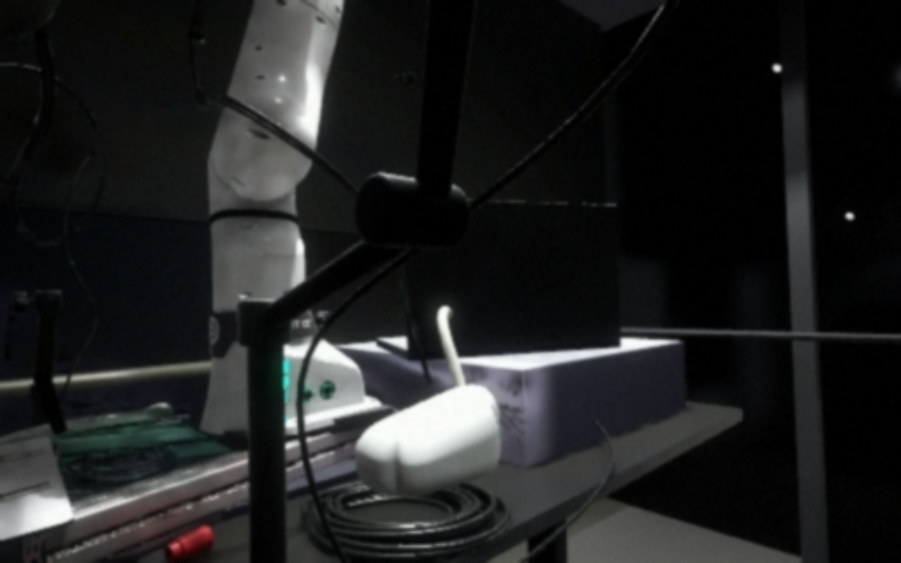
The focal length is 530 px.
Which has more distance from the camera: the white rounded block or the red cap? white rounded block
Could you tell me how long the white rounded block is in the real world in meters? 0.152
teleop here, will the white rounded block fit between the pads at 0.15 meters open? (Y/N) Y.
